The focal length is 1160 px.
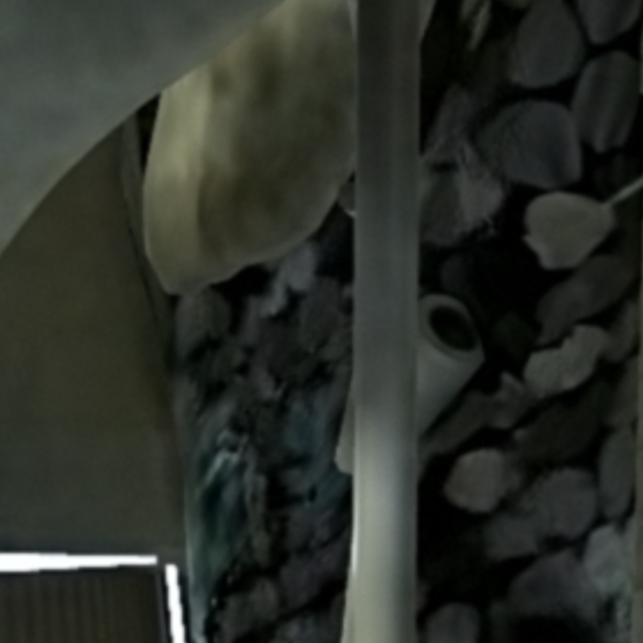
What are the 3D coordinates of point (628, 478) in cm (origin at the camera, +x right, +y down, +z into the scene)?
(16.4, 8.3, 61.8)

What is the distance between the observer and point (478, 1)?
0.772 meters

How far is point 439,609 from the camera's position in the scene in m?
0.797

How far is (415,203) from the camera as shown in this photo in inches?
4.59

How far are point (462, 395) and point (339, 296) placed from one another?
18.2 centimetres

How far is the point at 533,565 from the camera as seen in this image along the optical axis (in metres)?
0.704

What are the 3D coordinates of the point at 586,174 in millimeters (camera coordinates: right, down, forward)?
(166, -93, 726)

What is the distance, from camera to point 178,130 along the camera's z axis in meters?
0.273

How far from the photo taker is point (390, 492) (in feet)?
0.382

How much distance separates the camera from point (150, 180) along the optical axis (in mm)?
300

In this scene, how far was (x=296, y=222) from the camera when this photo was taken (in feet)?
0.771

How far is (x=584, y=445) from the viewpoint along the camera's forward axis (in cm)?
66.4

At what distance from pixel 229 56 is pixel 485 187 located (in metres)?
0.573

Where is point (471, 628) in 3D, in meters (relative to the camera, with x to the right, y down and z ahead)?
(0.098, 0.200, 0.759)
